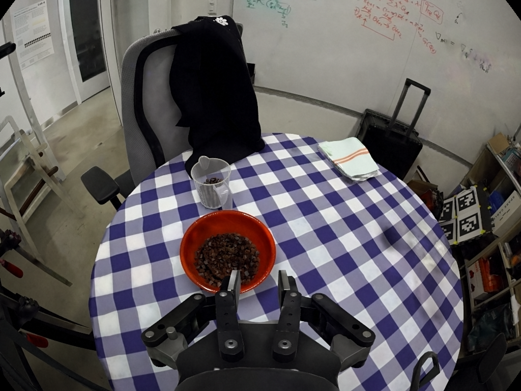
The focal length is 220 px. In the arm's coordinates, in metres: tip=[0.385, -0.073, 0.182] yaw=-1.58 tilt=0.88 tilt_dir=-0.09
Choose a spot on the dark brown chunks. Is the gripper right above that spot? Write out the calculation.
Dark brown chunks: at (215, 276)
Spot straight below the gripper: (249, 314)
Gap right in the image: about -0.061 m
Gap up in the image: about 0.062 m
Image right, in the arm's axes = (cos(yaw), sin(yaw)) = (cos(-1.58), sin(-1.58)) = (-0.009, -1.000)
Image up, in the arm's axes = (-sin(yaw), cos(yaw)) = (1.000, -0.009)
Move = gap right * image right + gap up * image up = -0.061 * (-0.009, -1.000) + 0.062 * (1.000, -0.009) = (0.063, 0.060) m
New position = tip + move = (0.385, -0.073) + (0.063, 0.060) = (0.448, -0.013) m
Length of the move = sqrt(0.063^2 + 0.060^2) = 0.087 m
Lined up (within 0.02 m)? 0.087 >= 0.02, so no
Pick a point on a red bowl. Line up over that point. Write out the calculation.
Red bowl: at (247, 222)
Spot straight below the gripper: (249, 314)
Gap right in the image: about -0.011 m
Gap up in the image: about 0.165 m
Image right, in the arm's axes = (cos(yaw), sin(yaw)) = (cos(-1.58), sin(-1.58)) = (-0.009, -1.000)
Image up, in the arm's axes = (-sin(yaw), cos(yaw)) = (1.000, -0.009)
Move = gap right * image right + gap up * image up = -0.011 * (-0.009, -1.000) + 0.165 * (1.000, -0.009) = (0.165, 0.010) m
New position = tip + move = (0.385, -0.073) + (0.165, 0.010) = (0.550, -0.063) m
Length of the move = sqrt(0.165^2 + 0.010^2) = 0.165 m
Lined up already (within 0.02 m)? 0.165 >= 0.02, so no
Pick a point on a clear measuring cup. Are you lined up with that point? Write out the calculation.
Clear measuring cup: at (211, 198)
Spot straight below the gripper: (249, 314)
Gap right in the image: about -0.087 m
Gap up in the image: about 0.220 m
Image right, in the arm's axes = (cos(yaw), sin(yaw)) = (cos(-1.58), sin(-1.58)) = (-0.009, -1.000)
Image up, in the arm's axes = (-sin(yaw), cos(yaw)) = (1.000, -0.009)
Move = gap right * image right + gap up * image up = -0.087 * (-0.009, -1.000) + 0.220 * (1.000, -0.009) = (0.221, 0.085) m
New position = tip + move = (0.385, -0.073) + (0.221, 0.085) = (0.606, 0.012) m
Length of the move = sqrt(0.221^2 + 0.085^2) = 0.237 m
Lined up (within 0.02 m)? 0.237 >= 0.02, so no
